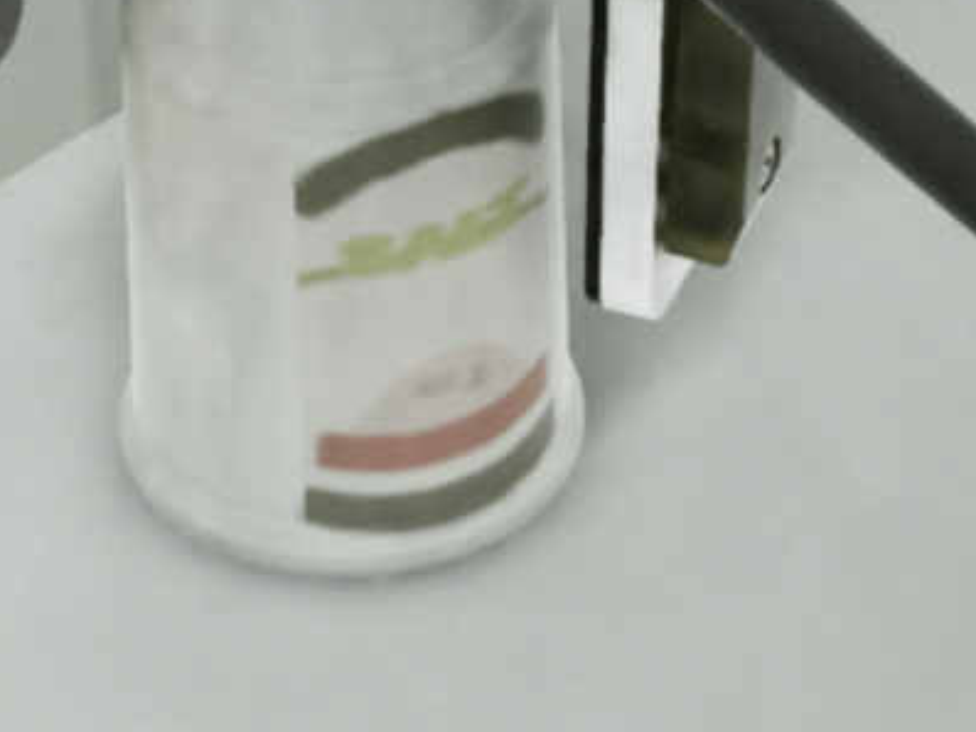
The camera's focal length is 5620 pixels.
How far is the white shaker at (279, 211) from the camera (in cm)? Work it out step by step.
Physical size: about 3.9 cm
Edges: (127, 211), (562, 211)
Size in pixels = 562 - 127 = 435 px
Depth = focal length * physical size / size in pixels = 5620 * 3.9 / 435 = 50.4 cm
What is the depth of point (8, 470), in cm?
53.1
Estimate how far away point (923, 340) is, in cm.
54.4
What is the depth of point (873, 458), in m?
0.530
